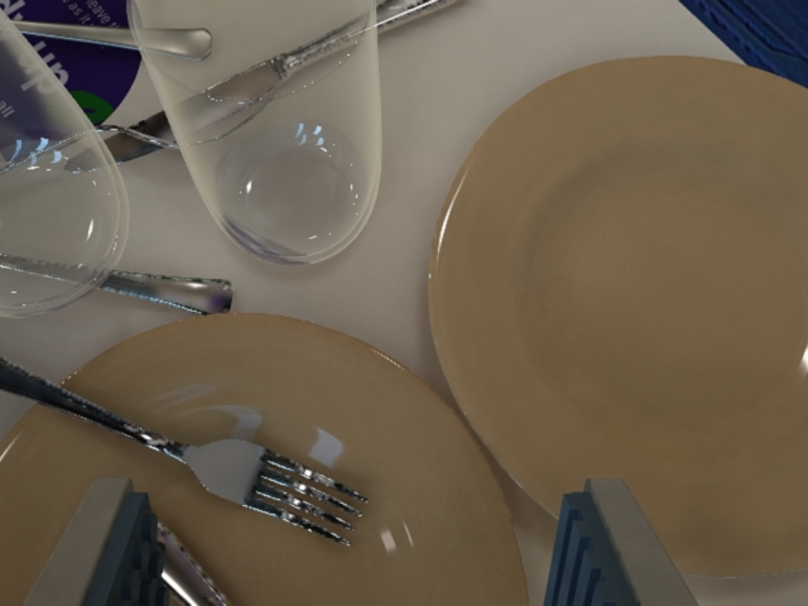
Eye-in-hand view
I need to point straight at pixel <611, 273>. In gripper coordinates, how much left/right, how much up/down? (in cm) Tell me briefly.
Move the gripper 11.6 cm right and 7.4 cm down.
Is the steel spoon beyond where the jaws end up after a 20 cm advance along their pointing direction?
Yep.
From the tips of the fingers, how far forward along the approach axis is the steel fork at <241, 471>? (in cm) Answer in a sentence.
Depth-wise, along the approach, the steel fork at <241, 471> lies in front of the fingers by 16.4 cm.
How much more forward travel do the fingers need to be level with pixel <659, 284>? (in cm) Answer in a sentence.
Depth-wise, along the approach, pixel <659, 284> lies in front of the fingers by 22.4 cm.
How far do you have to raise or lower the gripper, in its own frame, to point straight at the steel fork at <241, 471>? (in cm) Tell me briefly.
Shift 13.3 cm down.
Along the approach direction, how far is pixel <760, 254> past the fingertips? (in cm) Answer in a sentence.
Pixel <760, 254> lies ahead of the gripper tips, along the gripper axis, by 23.3 cm.
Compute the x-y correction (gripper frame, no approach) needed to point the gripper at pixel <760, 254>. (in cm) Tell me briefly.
It's 18.4 cm right and 6.7 cm down.
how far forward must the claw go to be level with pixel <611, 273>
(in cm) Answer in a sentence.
The forward distance from the fingertips along the gripper's axis to pixel <611, 273> is 22.8 cm.
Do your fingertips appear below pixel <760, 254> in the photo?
Yep.
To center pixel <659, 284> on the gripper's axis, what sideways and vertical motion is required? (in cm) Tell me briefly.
It's 13.7 cm right and 7.7 cm down.
